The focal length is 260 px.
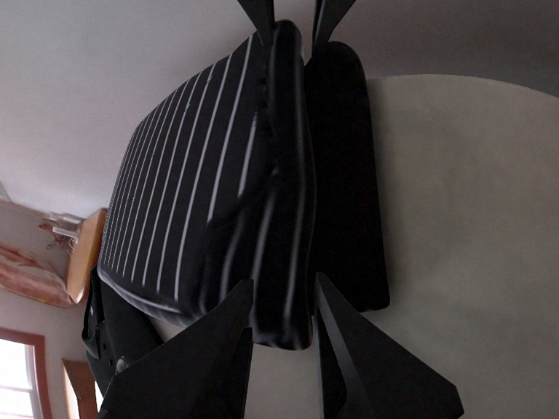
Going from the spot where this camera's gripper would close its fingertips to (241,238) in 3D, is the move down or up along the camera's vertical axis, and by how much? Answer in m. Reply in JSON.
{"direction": "up", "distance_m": 0.020}

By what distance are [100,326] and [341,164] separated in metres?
0.43

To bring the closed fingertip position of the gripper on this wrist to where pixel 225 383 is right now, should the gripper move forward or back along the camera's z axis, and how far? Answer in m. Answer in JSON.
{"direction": "back", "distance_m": 0.031}

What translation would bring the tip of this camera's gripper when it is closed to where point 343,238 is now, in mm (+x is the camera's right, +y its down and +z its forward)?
(26, -19, 2)

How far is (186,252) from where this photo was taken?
11.1 cm

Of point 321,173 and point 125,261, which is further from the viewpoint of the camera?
point 125,261

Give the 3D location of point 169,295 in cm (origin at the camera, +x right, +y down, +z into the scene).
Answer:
(-5.4, 4.2, 11.3)

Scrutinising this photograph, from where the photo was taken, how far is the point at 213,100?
0.14m

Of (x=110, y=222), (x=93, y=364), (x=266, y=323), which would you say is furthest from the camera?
(x=93, y=364)

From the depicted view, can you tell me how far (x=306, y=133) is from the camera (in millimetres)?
118

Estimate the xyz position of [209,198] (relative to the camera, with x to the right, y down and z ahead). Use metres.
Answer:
(-0.031, -0.005, 0.111)

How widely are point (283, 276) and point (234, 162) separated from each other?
0.05m

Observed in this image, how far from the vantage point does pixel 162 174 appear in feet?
0.49

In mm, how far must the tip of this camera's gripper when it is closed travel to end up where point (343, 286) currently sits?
25

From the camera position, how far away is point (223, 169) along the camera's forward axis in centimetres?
11.1

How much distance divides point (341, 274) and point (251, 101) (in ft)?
0.30

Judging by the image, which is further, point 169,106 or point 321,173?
point 169,106

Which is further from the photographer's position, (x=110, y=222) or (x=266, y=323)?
(x=110, y=222)

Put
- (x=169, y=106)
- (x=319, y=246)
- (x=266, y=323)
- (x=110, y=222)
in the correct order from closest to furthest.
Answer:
(x=266, y=323), (x=319, y=246), (x=169, y=106), (x=110, y=222)

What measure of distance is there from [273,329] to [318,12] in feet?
0.58

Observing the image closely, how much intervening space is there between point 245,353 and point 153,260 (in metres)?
0.08

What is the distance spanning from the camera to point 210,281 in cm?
9.8

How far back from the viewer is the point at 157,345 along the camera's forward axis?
197mm

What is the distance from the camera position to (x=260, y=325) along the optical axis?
0.09 meters

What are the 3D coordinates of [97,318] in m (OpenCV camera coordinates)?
(-0.296, 0.179, 0.318)

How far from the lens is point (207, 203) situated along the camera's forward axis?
0.11m

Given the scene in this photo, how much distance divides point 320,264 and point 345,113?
81 mm
